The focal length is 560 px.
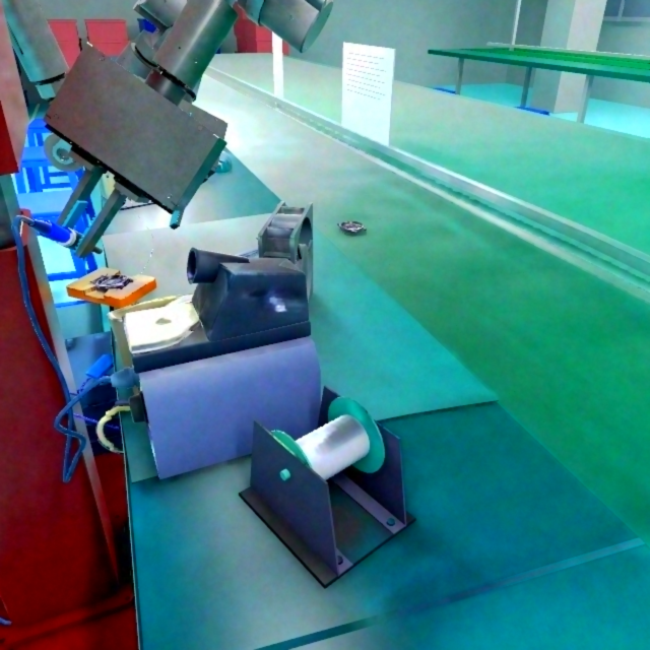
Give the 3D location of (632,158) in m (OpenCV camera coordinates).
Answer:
(0.818, -0.442, 1.489)

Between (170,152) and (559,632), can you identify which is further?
(170,152)

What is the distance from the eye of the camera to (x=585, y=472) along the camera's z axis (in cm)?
47.8

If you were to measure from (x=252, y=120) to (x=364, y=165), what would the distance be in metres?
0.734

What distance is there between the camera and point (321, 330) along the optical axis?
68.0 cm

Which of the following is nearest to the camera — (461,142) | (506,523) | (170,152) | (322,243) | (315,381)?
(506,523)

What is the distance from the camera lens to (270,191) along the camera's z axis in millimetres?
1210

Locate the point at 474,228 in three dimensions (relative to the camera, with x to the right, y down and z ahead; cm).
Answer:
(27.1, -17.6, 101.3)

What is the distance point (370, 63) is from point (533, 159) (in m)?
0.495

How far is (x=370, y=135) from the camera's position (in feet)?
4.781

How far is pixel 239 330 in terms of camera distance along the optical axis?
0.452 metres

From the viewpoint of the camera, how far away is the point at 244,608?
1.209ft

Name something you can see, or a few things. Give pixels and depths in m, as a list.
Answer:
- black soldering iron stand (275, 313): 0.460 m
- blue cord (33, 318): 0.479 m
- white sponge (184, 319): 0.470 m

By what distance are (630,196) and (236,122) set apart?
1290mm

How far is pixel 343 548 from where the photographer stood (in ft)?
1.326

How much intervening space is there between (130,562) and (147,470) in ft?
1.543

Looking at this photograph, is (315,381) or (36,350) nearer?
(315,381)

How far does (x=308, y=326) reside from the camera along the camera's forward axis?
477mm
